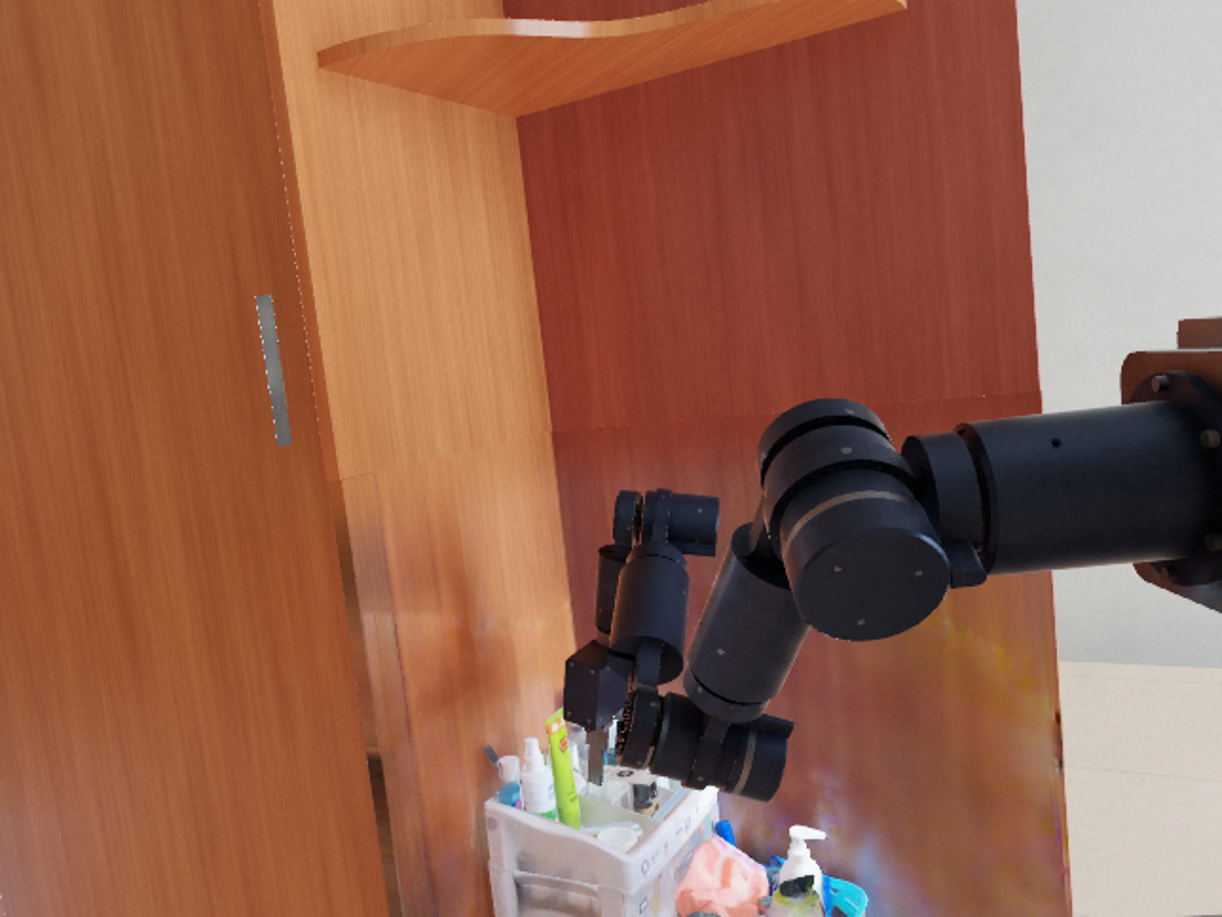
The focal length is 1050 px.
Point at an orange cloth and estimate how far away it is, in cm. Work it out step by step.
Position in the image: (735, 895)
Edges: (689, 871), (757, 900)
Size in pixels = √((757 − 689)² + (900 − 871)²) = 74 px
Actual size ≈ 9.1 cm
Distance = focal length × actual size / size in pixels = 1050 × 9.1 / 74 = 129.1 cm
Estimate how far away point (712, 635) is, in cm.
82.9
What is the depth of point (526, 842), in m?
1.229
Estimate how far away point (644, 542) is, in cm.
111.5
